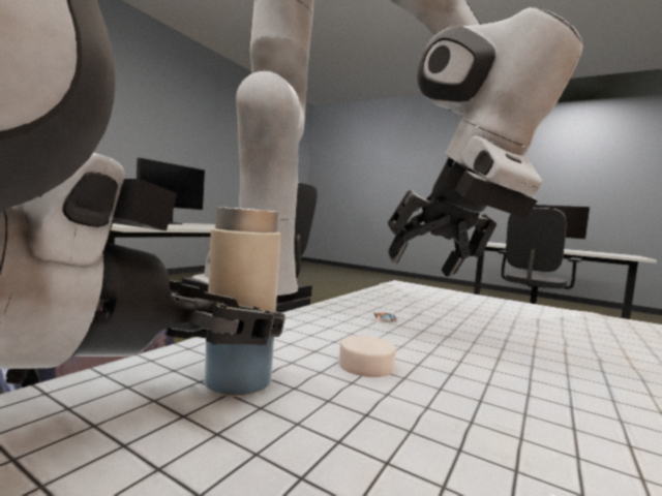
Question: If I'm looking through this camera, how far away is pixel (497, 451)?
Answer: 27.7 centimetres

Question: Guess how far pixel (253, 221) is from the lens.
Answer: 32.0 centimetres

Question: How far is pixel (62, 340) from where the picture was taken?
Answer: 19.9 centimetres

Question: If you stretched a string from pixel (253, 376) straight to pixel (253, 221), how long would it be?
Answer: 13.9 centimetres

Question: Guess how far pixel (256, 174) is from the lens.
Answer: 66.4 centimetres

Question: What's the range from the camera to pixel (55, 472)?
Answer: 22.1 centimetres

